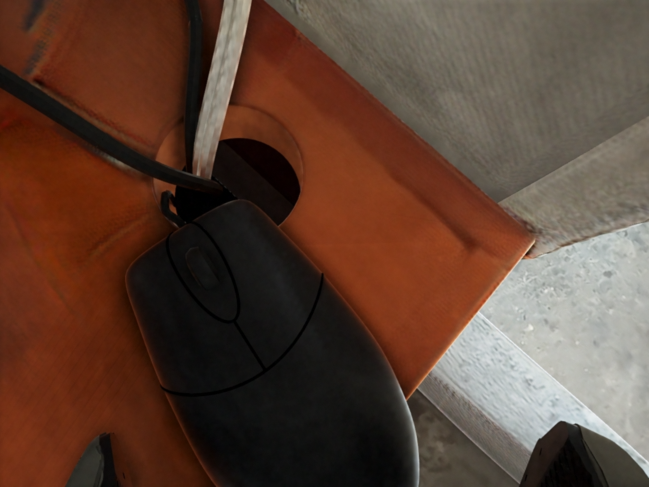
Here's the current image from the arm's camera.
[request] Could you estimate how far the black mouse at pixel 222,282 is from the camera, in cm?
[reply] It's 10.9 cm away.
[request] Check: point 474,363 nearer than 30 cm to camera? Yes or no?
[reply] No
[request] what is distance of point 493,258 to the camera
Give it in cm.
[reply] That's 14.9 cm.
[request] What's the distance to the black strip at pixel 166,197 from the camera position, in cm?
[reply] Roughly 13.8 cm.
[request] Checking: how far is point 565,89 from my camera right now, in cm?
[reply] Point 565,89 sits about 10.1 cm away.
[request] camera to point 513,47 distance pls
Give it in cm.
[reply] I'd say 10.2 cm.
